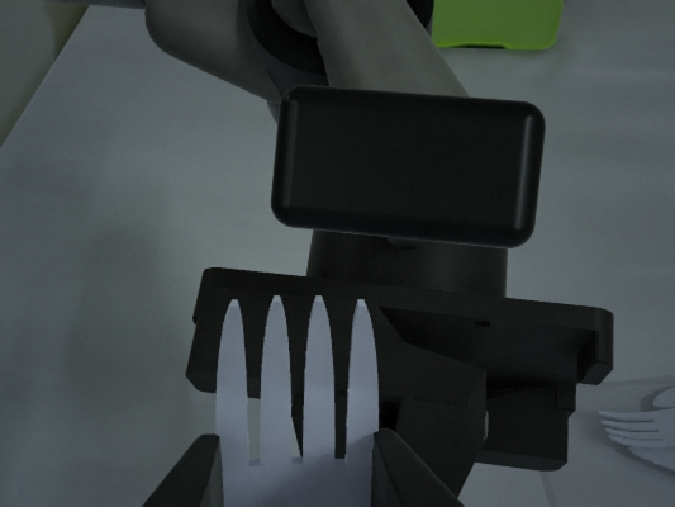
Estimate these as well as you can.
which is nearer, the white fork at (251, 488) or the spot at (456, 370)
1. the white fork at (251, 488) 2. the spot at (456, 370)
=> 1. the white fork at (251, 488)
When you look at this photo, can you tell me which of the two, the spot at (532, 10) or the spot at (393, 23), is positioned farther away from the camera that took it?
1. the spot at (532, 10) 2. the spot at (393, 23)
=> 1. the spot at (532, 10)
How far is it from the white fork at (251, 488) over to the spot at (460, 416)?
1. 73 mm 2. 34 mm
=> 1. 73 mm
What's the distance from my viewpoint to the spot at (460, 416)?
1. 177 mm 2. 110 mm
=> 1. 177 mm
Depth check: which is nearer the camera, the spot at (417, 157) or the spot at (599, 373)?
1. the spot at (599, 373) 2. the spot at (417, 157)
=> 2. the spot at (417, 157)
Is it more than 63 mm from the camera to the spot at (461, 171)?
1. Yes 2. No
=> 1. Yes
